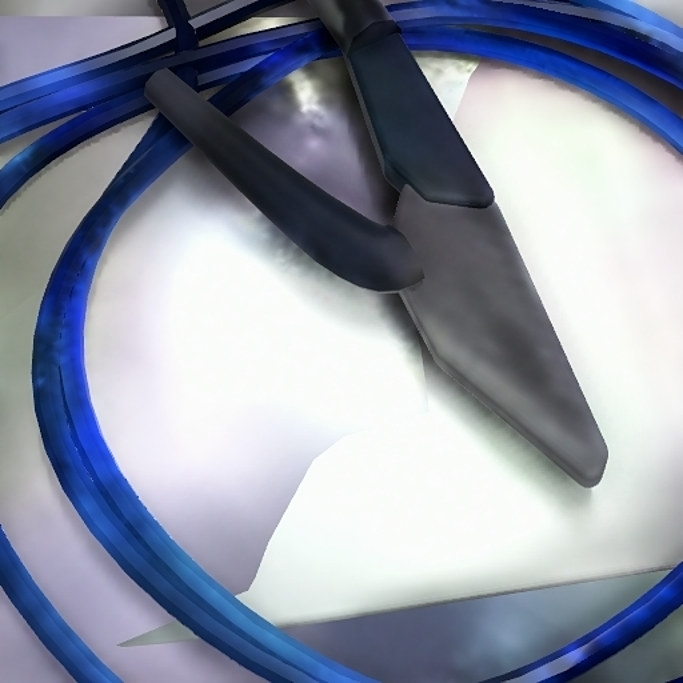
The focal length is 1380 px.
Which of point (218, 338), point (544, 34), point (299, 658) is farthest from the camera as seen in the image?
point (544, 34)

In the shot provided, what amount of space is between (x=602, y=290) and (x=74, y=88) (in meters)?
0.135

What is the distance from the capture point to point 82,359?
299 mm

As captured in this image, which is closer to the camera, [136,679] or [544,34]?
[136,679]

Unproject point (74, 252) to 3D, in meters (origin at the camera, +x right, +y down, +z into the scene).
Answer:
(-0.060, -0.020, 0.307)

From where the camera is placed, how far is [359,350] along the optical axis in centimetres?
30.6

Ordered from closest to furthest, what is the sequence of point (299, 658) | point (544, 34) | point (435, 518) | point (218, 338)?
1. point (299, 658)
2. point (435, 518)
3. point (218, 338)
4. point (544, 34)

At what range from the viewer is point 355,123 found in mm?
335

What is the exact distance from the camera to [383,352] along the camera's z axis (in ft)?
1.003

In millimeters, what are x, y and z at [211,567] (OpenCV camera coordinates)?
(-27, 47, 285)

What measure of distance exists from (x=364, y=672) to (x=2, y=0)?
0.199 m

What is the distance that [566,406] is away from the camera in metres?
0.279

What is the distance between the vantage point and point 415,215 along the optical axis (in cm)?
30.2

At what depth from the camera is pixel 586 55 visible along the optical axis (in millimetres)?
341

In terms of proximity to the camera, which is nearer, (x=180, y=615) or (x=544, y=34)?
(x=180, y=615)

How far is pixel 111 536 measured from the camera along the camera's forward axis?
10.90 inches

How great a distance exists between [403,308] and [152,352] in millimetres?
57

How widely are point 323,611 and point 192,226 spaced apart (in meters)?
0.098

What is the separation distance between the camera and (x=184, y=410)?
30.2 centimetres

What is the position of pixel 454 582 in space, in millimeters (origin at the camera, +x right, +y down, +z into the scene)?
(23, 49, 281)

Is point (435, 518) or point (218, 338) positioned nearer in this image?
point (435, 518)

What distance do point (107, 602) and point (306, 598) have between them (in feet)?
0.134

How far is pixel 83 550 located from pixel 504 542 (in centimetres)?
8.8
